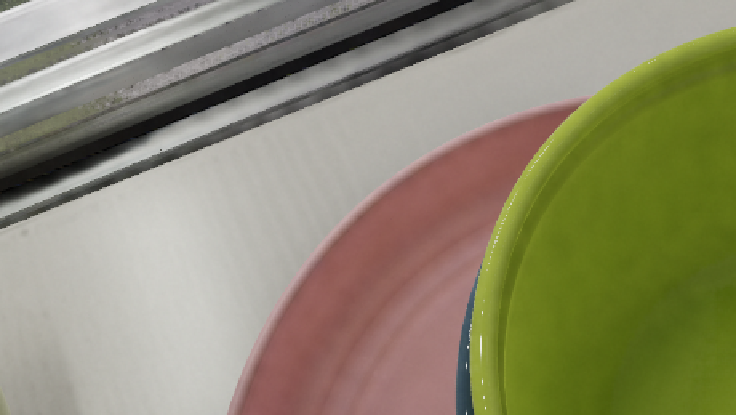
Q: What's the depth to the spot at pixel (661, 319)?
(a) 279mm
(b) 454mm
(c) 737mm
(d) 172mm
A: d
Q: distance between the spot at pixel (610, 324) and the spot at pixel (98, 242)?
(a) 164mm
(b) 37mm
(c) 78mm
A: a
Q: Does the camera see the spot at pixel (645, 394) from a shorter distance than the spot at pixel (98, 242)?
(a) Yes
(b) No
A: a
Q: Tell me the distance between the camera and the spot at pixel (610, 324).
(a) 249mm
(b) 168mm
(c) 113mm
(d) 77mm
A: b
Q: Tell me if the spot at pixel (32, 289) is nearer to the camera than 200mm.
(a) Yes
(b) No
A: b
